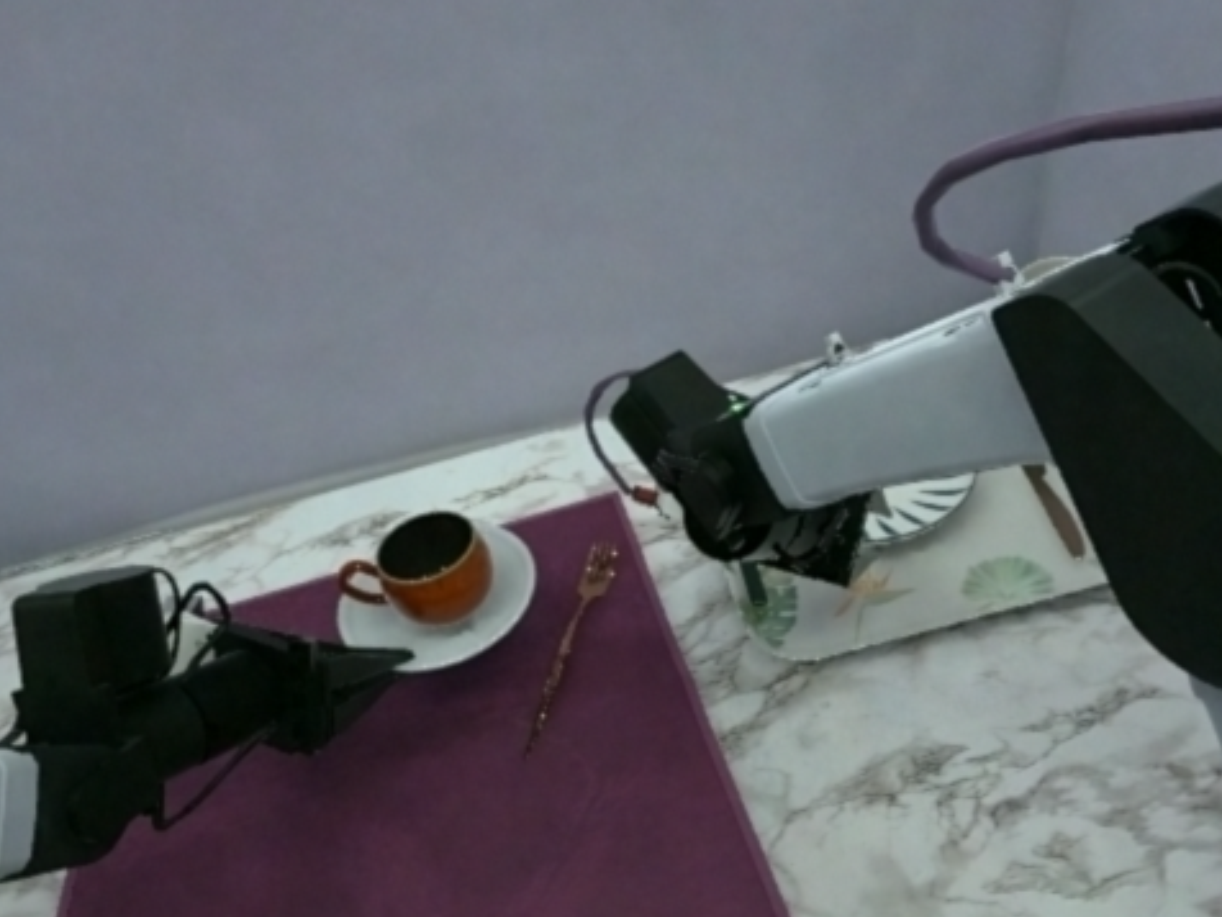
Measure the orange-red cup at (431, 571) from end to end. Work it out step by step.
True span: about 8.7 cm
Edges: (385, 605), (482, 534)
Span in pixels = sqrt((482 - 385)^2 + (605 - 534)^2) = 120 px
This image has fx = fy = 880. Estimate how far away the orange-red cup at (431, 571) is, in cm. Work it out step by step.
Distance from the camera = focal length * true span / span in pixels = 880 * 8.7 / 120 = 63.8 cm
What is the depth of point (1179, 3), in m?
0.69
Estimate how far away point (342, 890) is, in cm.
59.6
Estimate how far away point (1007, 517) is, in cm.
74.8
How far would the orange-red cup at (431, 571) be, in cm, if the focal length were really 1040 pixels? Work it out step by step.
Distance from the camera = focal length * true span / span in pixels = 1040 * 8.7 / 120 = 75.4 cm
